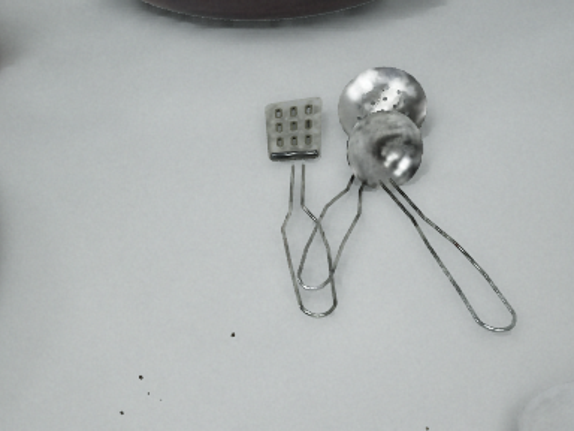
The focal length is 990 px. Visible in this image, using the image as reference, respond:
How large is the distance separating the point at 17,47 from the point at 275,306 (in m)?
0.283

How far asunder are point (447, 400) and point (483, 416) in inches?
0.60

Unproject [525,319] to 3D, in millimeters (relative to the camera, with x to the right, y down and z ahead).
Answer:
(100, 44, 416)

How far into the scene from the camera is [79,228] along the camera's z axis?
479mm

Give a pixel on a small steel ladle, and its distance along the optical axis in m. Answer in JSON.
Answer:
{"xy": [383, 165], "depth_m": 0.489}

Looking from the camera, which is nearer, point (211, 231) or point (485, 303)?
point (485, 303)

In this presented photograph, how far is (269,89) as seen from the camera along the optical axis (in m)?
0.557

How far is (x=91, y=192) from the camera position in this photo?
49.9 cm

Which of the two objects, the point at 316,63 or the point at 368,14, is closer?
the point at 316,63

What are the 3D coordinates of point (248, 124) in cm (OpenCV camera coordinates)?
(-2.1, -4.9, 53.3)

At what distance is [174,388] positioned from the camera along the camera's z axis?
15.77 inches

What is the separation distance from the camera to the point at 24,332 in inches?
16.88

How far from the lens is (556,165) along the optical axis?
49.0 cm

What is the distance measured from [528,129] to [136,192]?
0.204 metres

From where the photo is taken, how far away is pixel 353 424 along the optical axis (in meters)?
0.382

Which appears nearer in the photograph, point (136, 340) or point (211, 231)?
point (136, 340)

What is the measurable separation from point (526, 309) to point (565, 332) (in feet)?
0.064

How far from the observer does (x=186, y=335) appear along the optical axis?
42.2 centimetres

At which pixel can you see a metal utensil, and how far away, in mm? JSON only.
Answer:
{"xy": [272, 120], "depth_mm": 522}
